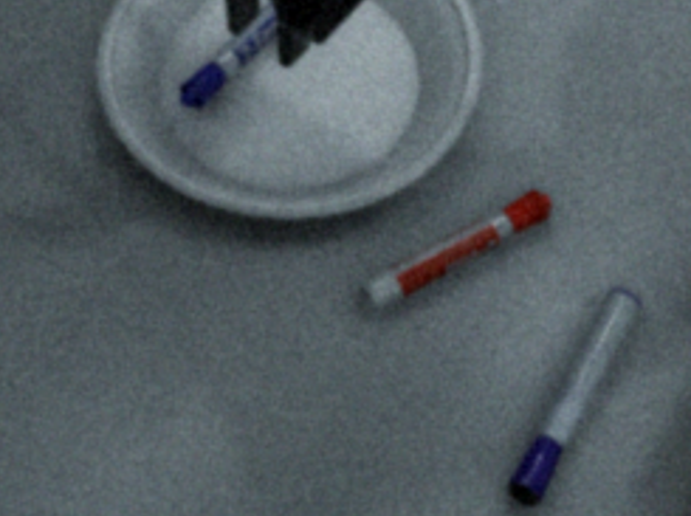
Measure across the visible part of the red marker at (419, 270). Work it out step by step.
Actual span ≈ 9.2 cm
Edges: (364, 301), (510, 221)
Span in pixels = √((510 - 364)² + (301 - 221)²) = 166 px
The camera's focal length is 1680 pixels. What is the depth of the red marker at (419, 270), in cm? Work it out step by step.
Depth = focal length × actual span / span in pixels = 1680 × 9.2 / 166 = 93.1 cm
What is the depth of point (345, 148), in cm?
97.6
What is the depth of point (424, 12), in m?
1.02
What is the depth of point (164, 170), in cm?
93.2
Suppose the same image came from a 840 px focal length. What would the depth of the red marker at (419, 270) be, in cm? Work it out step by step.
Depth = focal length × actual span / span in pixels = 840 × 9.2 / 166 = 46.6 cm
